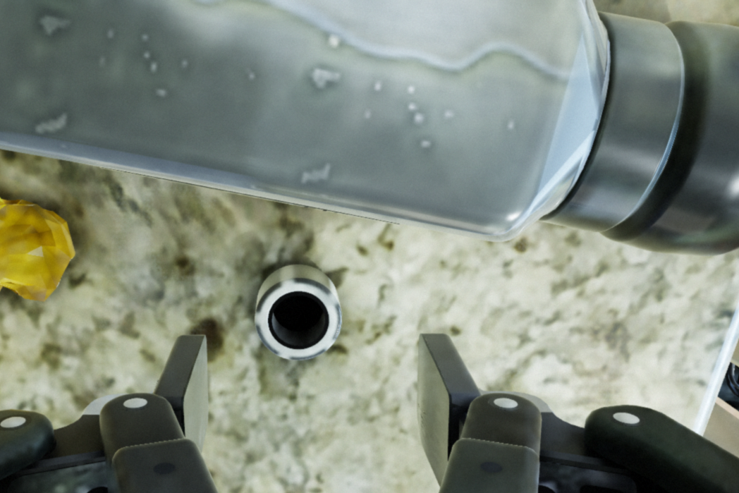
the crumpled wrapper left-right relation to gripper: Left
the small hollow cylinder camera range: 20.8 cm
fingertips to the spot at pixel [729, 414] along approach axis: 19.2 cm
planar TCP move to the small hollow cylinder: Left by 0.4 cm, up by 0.2 cm
axial distance tip to the crumpled wrapper: 2.6 cm
